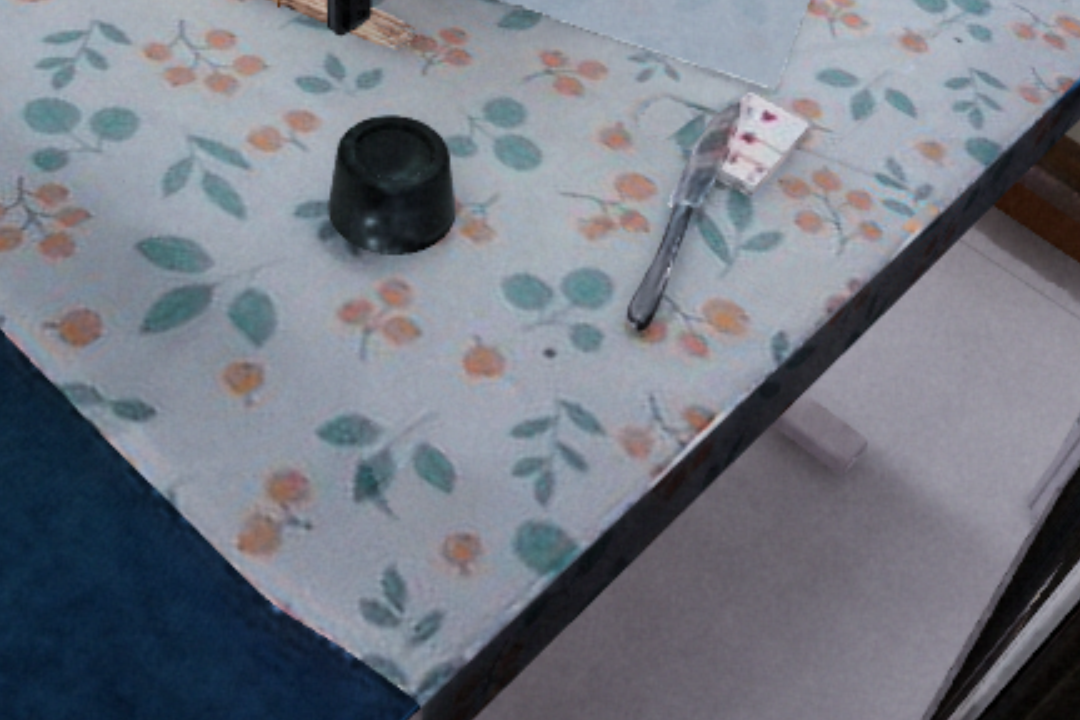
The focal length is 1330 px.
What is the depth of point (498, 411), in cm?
74.6
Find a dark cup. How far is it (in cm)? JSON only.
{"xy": [398, 183], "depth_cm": 77.2}
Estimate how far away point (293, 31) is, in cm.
91.2
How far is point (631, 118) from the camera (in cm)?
91.9
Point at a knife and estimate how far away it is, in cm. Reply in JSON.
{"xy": [666, 256], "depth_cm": 82.5}
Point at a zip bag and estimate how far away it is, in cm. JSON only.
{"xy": [753, 16], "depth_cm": 101.4}
